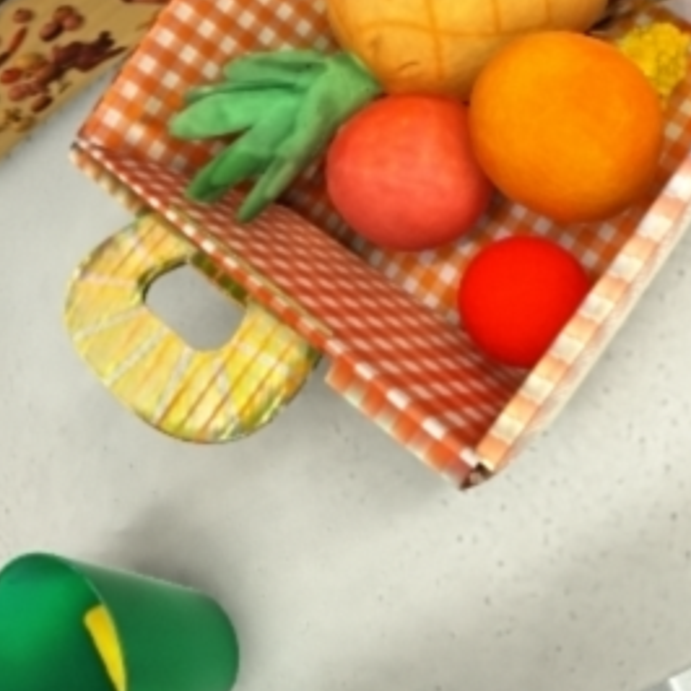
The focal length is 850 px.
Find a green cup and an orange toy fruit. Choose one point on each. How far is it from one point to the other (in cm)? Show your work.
Green cup: at (68, 679), depth ≈ 29.9 cm
Orange toy fruit: at (536, 110), depth ≈ 21.5 cm
Difference in the image plane ≈ 25.0 cm
Depth difference = 29.9 - 21.5 = 8.4 cm
Distance = √(difference in the image plane² + depth difference²) = √(25.0² + 8.4²) = 26.4 cm
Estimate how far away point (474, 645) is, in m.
0.279
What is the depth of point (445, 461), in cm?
18.5
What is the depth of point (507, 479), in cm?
28.3
